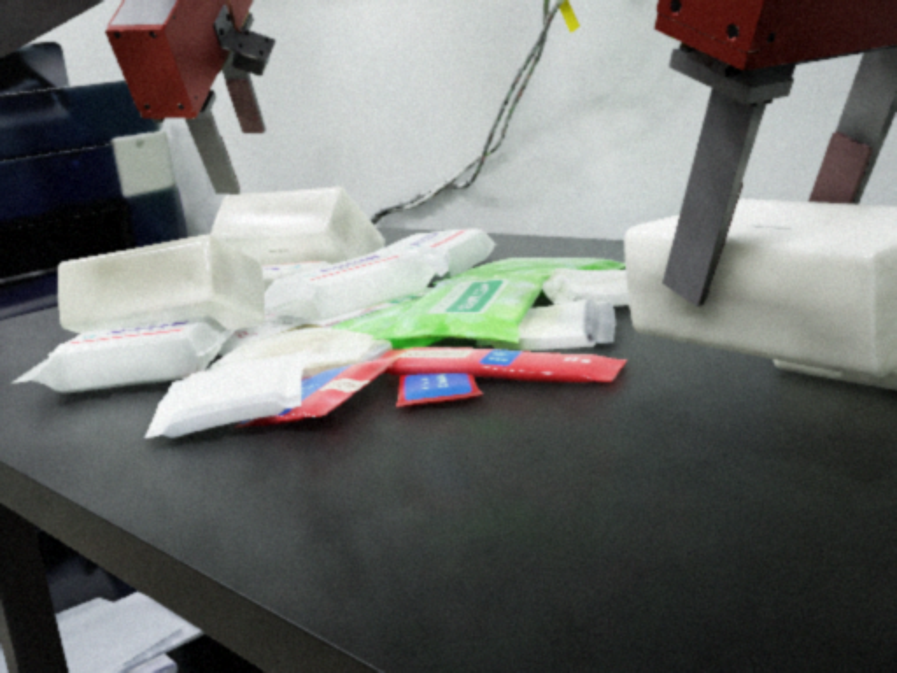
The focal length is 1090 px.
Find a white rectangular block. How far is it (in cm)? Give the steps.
Location: (155, 276)
Endpoints: (57, 285), (262, 281)
Size in the image = sqrt((262 - 57)**2 + (285 - 281)**2) = 205 px
Actual size ~ 14.2 cm
Depth = focal length * actual size / size in the image = 1090 * 14.2 / 205 = 75.5 cm
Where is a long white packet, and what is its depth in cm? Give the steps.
Location: (200, 407)
Endpoints: (156, 412), (301, 379)
Size in the image = sqrt((301 - 156)**2 + (412 - 379)**2) = 149 px
Actual size ~ 8.8 cm
Depth = focal length * actual size / size in the image = 1090 * 8.8 / 149 = 64.4 cm
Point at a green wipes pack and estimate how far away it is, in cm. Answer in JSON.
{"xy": [489, 309], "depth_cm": 70.3}
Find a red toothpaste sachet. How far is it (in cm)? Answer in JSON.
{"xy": [500, 365], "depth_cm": 62.7}
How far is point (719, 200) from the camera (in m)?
0.42
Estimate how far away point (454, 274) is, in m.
0.92
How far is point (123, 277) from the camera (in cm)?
75.4
